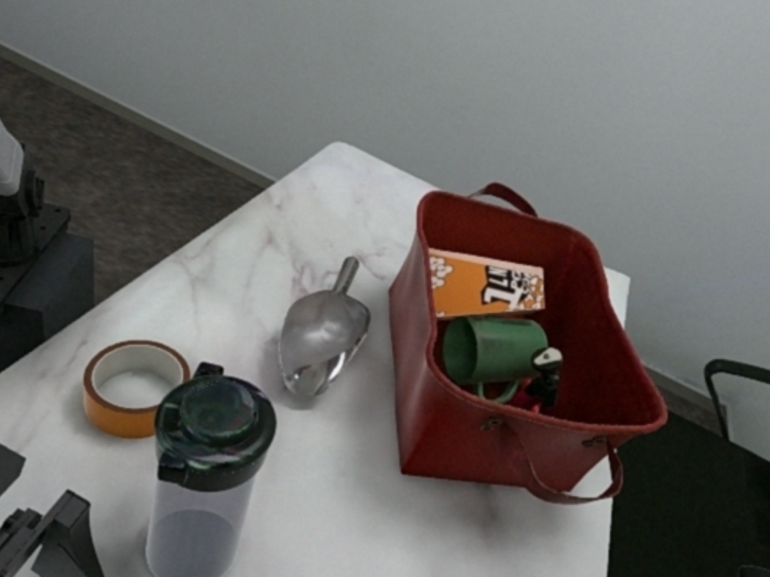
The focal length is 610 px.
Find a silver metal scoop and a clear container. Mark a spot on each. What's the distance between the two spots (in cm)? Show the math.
Silver metal scoop: at (322, 352), depth ≈ 76.8 cm
Clear container: at (195, 462), depth ≈ 39.5 cm
Offset across the image ≈ 4.1 cm
Depth offset = 76.8 - 39.5 = 37.3 cm
Distance = sqrt(offset across the image^2 + depth offset^2) = sqrt(4.1^2 + 37.3^2) = 37.5 cm
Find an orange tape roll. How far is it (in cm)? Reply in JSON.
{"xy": [149, 359], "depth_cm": 65.0}
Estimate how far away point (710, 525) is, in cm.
117.9
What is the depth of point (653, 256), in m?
1.95
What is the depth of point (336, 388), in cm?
73.5
